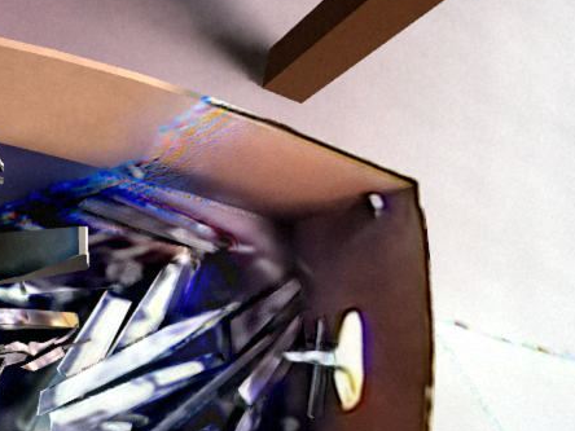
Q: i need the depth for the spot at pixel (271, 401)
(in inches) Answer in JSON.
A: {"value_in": 24.7}
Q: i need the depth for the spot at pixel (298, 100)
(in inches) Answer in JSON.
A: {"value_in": 31.2}
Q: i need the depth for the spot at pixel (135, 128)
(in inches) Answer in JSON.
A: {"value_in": 21.6}
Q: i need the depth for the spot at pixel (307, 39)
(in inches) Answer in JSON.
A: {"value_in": 28.0}
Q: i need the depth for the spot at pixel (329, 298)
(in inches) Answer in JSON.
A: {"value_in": 25.1}
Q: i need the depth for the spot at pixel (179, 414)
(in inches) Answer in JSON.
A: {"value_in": 22.3}
